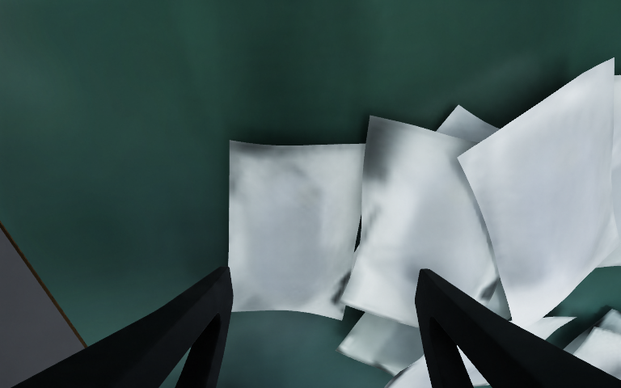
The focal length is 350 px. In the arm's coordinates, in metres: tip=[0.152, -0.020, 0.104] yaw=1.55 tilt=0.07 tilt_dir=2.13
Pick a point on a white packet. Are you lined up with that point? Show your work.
White packet: pixel (568, 205)
Where the gripper would land: (318, 232)
Offset right in the picture ≈ 0.086 m
Offset up in the picture ≈ 0.020 m
Picture right, in the arm's axes = (cos(yaw), sin(yaw)) = (cos(1.55), sin(1.55)) = (0.021, 1.000)
Picture up, in the arm's axes = (-sin(yaw), cos(yaw)) = (-1.000, 0.021)
Move = offset right × picture right + offset up × picture up = 0.086 × (0.021, 1.000) + 0.020 × (-1.000, 0.021) = (-0.018, 0.086) m
New position = tip + move = (0.152, -0.020) + (-0.018, 0.086) = (0.134, 0.066) m
Distance to move = √((-0.018)² + 0.086²) = 0.088 m
Lined up (within 0.02 m)? 0.088 ≥ 0.02, so no
